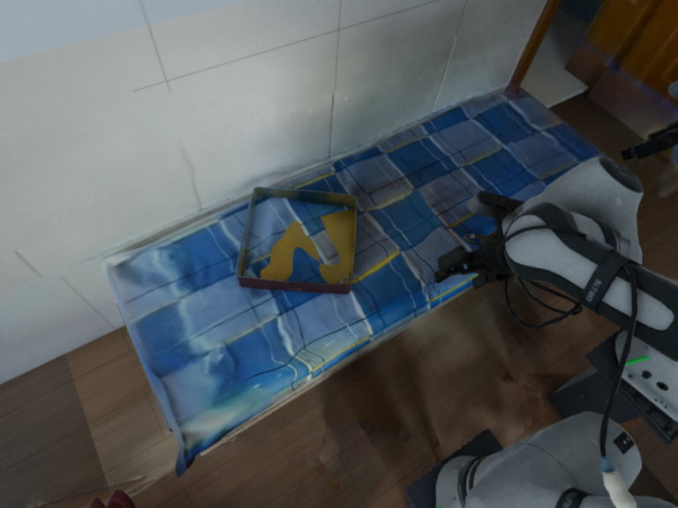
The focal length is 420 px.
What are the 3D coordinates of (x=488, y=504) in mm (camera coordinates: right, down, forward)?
(182, 304, 515)

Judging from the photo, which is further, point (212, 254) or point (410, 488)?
point (212, 254)

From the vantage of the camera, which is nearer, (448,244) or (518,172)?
(448,244)

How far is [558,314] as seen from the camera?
59.42 inches

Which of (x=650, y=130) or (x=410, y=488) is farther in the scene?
(x=650, y=130)

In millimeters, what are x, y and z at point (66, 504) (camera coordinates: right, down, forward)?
(-721, 665, 1121)

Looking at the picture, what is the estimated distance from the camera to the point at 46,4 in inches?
25.11

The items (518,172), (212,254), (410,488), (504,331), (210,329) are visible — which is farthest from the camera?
(504,331)

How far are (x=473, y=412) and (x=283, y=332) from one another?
0.708 meters

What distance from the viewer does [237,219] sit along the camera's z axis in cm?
113.8

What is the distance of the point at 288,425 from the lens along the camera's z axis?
1259mm

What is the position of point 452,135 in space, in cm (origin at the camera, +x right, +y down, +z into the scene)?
(36.6, -38.4, 136.8)

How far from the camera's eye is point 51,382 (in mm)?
1281

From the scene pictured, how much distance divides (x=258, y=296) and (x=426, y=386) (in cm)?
65.6

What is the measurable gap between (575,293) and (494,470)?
0.263 meters

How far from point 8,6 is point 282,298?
709 millimetres

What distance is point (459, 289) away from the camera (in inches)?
44.14

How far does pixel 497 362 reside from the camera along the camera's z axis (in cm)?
140.2

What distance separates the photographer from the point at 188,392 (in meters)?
0.898

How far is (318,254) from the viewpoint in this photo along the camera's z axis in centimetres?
109.9

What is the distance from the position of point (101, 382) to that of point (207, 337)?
0.573m

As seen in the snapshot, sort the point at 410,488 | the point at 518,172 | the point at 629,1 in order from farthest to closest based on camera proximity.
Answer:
1. the point at 629,1
2. the point at 518,172
3. the point at 410,488

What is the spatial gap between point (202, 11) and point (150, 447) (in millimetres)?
1122
